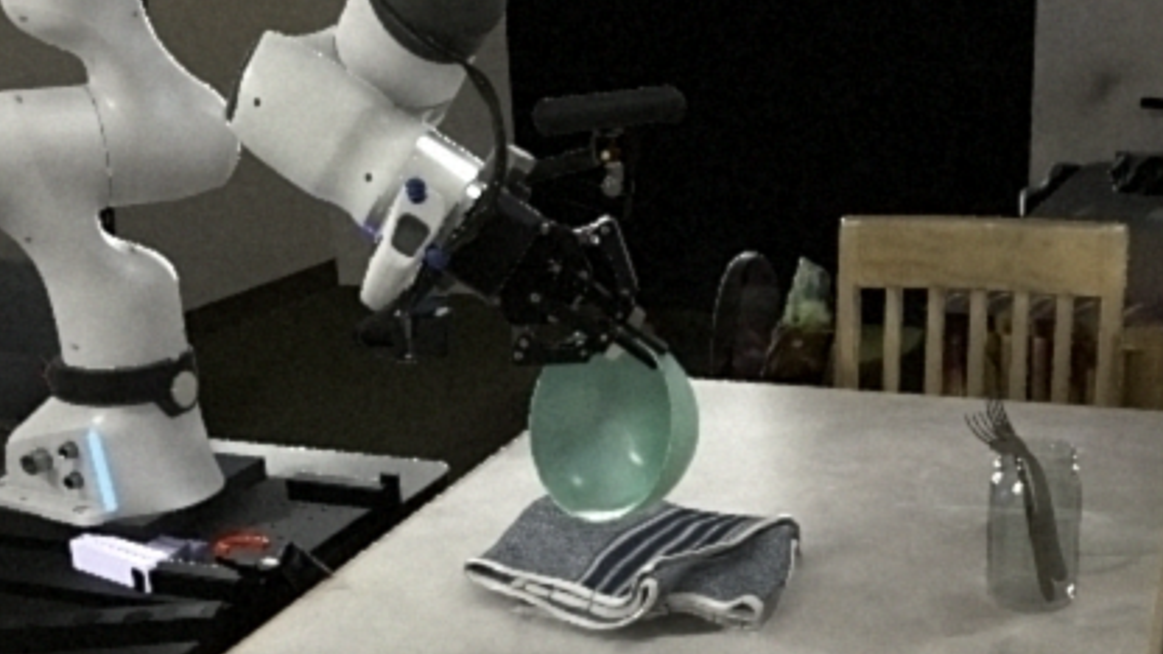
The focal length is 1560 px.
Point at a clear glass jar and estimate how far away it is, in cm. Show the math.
Location: (1030, 521)
Endpoints: (1034, 436), (1034, 614)
Apparent span = 614 − 436 = 178 px
Actual span ≈ 15.4 cm
Distance from the camera = focal length × actual span ÷ apparent span = 1560 × 15.4 ÷ 178 = 135.0 cm
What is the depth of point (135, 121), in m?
1.381
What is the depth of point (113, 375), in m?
1.428
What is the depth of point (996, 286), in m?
2.280
